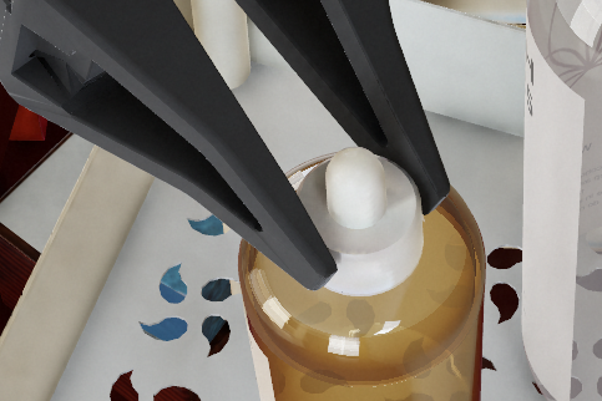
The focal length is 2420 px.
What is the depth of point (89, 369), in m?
0.64
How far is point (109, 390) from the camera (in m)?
0.64
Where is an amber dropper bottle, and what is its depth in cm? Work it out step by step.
Pixel: (345, 364)
Edge pixels: (256, 379), (482, 337)
Size in the image = sqrt((482 - 256)^2 + (379 - 337)^2) = 230 px
True size ≈ 4.8 cm
Depth = focal length * true size / size in the image = 2420 * 4.8 / 230 = 50.5 cm
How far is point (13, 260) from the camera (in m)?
0.92
